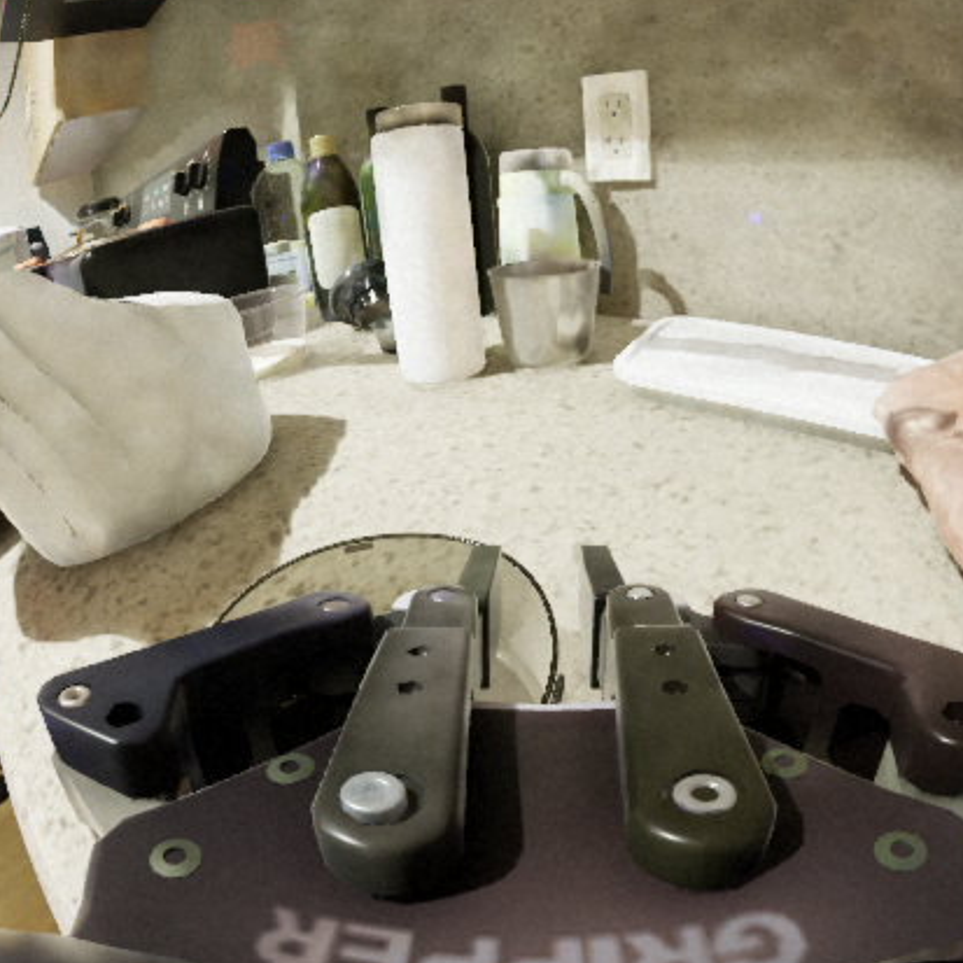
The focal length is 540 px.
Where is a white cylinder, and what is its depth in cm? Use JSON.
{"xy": [404, 194], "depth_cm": 35.6}
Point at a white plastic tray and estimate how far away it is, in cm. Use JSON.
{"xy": [800, 364], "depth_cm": 36.2}
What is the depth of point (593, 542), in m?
0.237
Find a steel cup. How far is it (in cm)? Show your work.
Pixel: (535, 339)
Edges: (496, 313), (594, 313)
Apparent size = 594 − 496 = 98 px
Actual size ≈ 7.9 cm
Depth = focal length × actual size / apparent size = 540 × 7.9 / 98 = 43.5 cm
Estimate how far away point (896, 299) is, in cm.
39.5
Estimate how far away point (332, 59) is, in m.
0.624
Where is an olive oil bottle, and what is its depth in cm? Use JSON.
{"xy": [343, 218], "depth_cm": 60.7}
